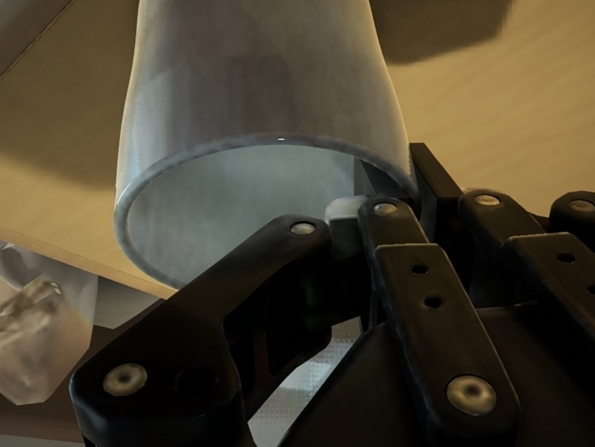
Roughly how much farther back than point column 524, row 366 is point column 185, row 209? [centimetres]
9.7 cm

distance camera point column 50, row 263
[centimetres]
80.4 cm

depth of point column 372, row 8
[centimetres]
20.5 cm

Okay, how far behind point column 149, row 246 does point column 104, row 129 sit? [centimetres]
9.3 cm

Report the depth value at point column 9, row 362. [centimetres]
71.6 cm

Could you work out the distance between point column 104, row 129 and point column 149, row 246? [centimetres]
11.3 cm

